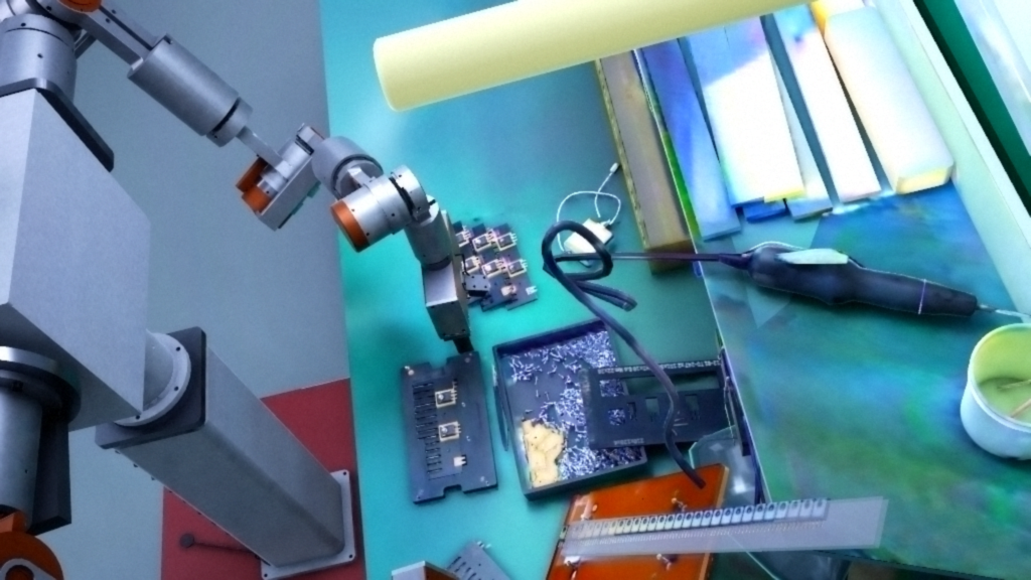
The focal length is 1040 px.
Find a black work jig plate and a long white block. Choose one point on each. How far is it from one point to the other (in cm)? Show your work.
Black work jig plate: pixel (470, 421), depth ≈ 148.3 cm
Long white block: pixel (895, 132), depth ≈ 120.5 cm
Difference across the image ≈ 62.3 cm
Depth difference = 148.3 - 120.5 = 27.8 cm
Distance = √(difference across the image² + depth difference²) = √(62.3² + 27.8²) = 68.2 cm
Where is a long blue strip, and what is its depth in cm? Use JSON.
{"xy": [666, 67], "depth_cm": 135.7}
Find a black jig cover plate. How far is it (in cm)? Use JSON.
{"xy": [615, 438], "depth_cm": 138.8}
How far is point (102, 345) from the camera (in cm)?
115.1
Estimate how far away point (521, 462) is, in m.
1.430
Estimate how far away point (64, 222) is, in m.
1.136
